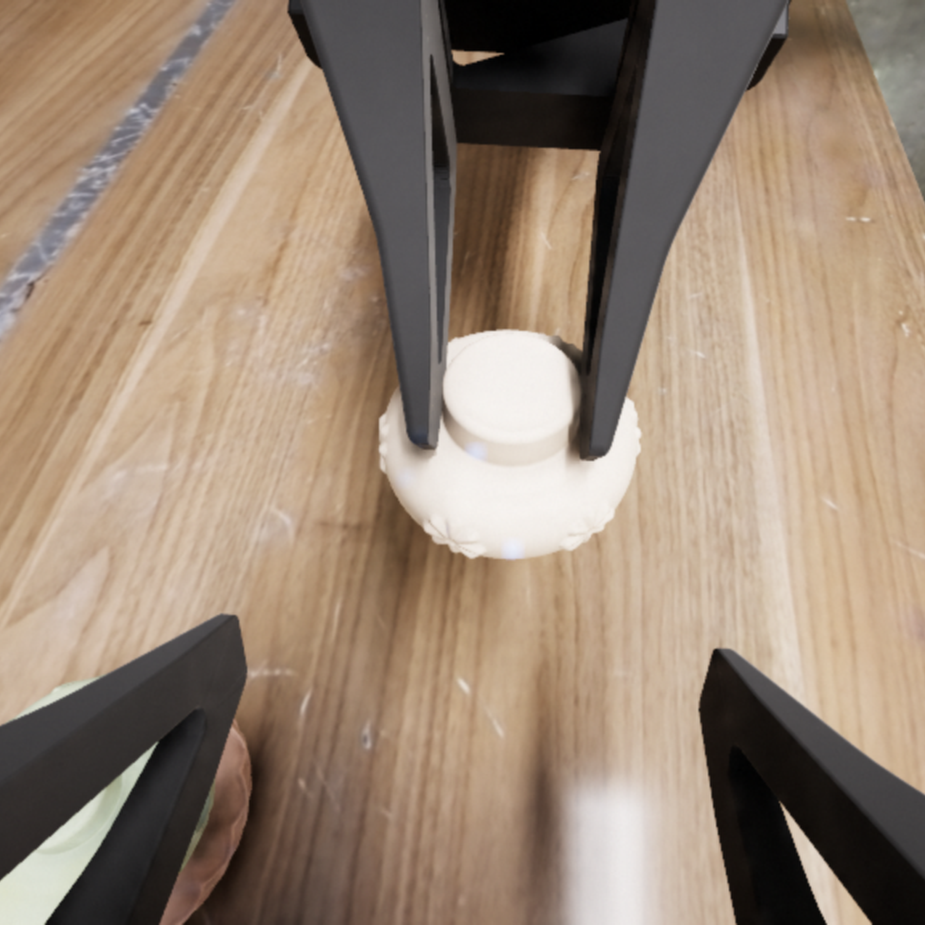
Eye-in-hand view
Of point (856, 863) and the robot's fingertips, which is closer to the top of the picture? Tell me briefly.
The robot's fingertips are nearer the top of the picture than point (856, 863).
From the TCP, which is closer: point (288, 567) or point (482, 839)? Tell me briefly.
Go with point (482, 839).
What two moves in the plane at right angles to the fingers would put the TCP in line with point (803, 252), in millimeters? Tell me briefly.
Just 157 mm right and 22 mm up.
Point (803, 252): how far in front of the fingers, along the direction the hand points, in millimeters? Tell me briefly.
Roughly 283 mm ahead of the tips.
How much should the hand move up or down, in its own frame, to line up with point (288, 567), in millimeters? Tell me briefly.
Move 66 mm down.
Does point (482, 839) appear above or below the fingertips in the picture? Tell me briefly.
In the picture, point (482, 839) is below the fingertips.
